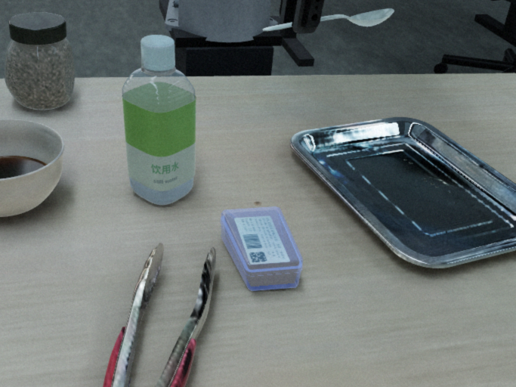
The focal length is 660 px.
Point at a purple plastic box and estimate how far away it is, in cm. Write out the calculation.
Location: (243, 230)
Edges: (233, 260), (292, 234)
Apparent span = sqrt((292 - 233)^2 + (260 - 234)^2) = 64 px
True span ≈ 5.5 cm
Distance from the camera = focal length * true span / apparent span = 660 * 5.5 / 64 = 56.7 cm
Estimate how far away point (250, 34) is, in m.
1.038
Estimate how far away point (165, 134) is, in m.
0.607
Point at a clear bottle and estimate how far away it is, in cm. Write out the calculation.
Location: (159, 107)
Edges: (159, 71), (159, 204)
Apparent span = 204 - 71 = 133 px
True span ≈ 13.0 cm
Distance from the camera = focal length * true span / apparent span = 660 * 13.0 / 133 = 64.5 cm
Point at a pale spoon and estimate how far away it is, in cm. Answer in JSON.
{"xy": [362, 18], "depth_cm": 61.1}
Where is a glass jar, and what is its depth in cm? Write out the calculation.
Location: (44, 83)
Edges: (4, 75), (74, 73)
Apparent span = sqrt((74 - 4)^2 + (75 - 73)^2) = 70 px
True span ≈ 8.4 cm
Distance from the camera = focal length * true span / apparent span = 660 * 8.4 / 70 = 79.2 cm
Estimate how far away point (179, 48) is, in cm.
108.8
